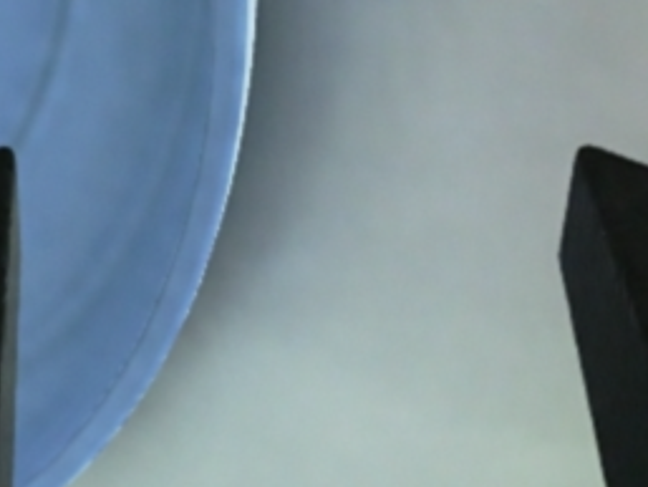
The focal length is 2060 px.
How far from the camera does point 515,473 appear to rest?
229mm

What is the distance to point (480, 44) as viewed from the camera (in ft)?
0.670

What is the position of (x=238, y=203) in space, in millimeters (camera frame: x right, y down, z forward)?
(-9, -4, 224)

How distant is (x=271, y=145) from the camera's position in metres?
0.219

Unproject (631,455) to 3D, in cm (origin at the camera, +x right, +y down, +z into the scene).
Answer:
(1.6, 1.1, 11.2)

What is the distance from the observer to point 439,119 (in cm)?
21.0

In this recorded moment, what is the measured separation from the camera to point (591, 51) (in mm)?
200

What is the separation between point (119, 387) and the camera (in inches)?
8.08

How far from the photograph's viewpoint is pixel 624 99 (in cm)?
20.1

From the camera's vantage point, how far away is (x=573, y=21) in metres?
0.199

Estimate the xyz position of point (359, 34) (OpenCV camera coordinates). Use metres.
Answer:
(0.003, -0.021, 0.208)

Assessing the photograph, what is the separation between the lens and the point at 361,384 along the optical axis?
0.230 meters
